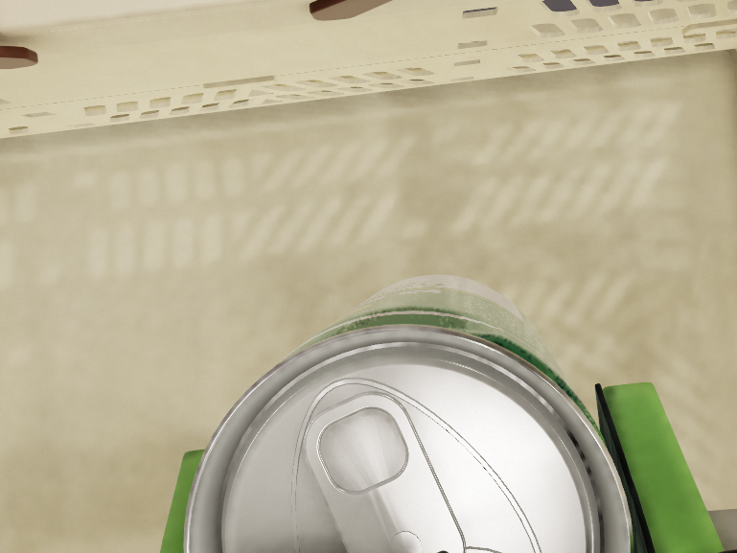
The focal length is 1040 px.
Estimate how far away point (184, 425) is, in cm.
41.4
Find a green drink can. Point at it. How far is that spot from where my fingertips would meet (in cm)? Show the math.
Where the fingertips would meet: pixel (417, 466), depth ≈ 15.9 cm
Green drink can: pixel (372, 514), depth ≈ 12.2 cm
Forward = object depth - fingertip depth = 12.2 - 15.9 = -3.7 cm
Right of the fingertips ≈ -0.6 cm
Down from the fingertips ≈ -0.3 cm
Straight-line distance = √(forward² + right² + down²) = √((-3.7)² + (-0.6)² + (-0.3)²) = 3.8 cm
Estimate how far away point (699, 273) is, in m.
0.408
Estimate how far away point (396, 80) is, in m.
0.366
